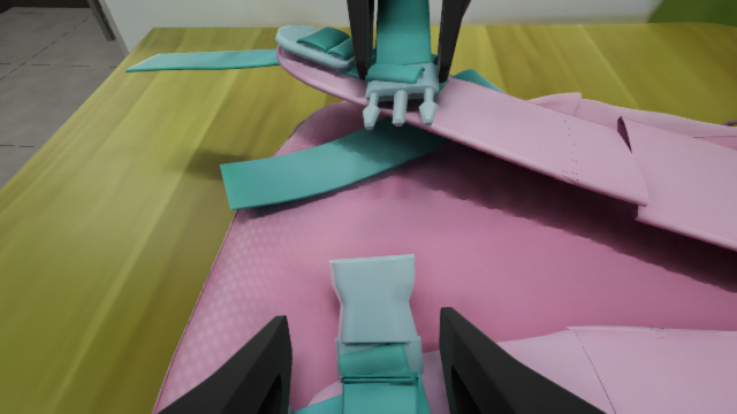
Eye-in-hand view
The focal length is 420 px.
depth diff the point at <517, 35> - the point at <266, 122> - 0.084 m
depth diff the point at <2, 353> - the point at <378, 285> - 0.068 m
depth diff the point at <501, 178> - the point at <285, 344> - 0.071 m
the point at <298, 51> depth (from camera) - 0.170 m
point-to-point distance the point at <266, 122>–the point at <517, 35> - 0.250 m
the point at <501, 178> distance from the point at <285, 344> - 0.114 m
